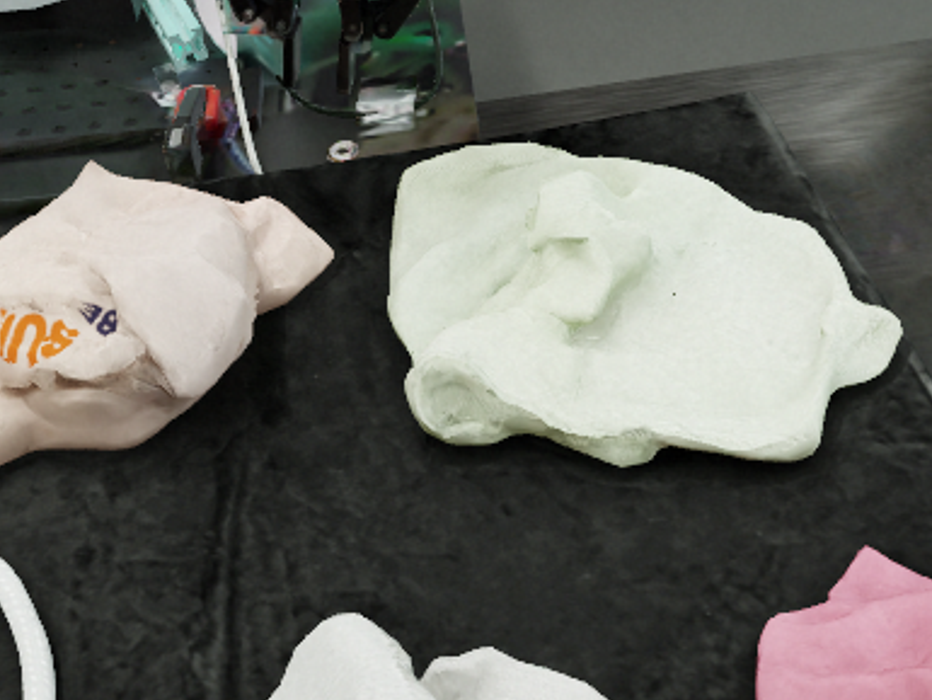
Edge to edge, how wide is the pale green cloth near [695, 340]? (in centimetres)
24.7cm
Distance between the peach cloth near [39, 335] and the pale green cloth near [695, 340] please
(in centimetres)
31.7cm
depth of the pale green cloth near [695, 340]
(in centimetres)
53.3cm
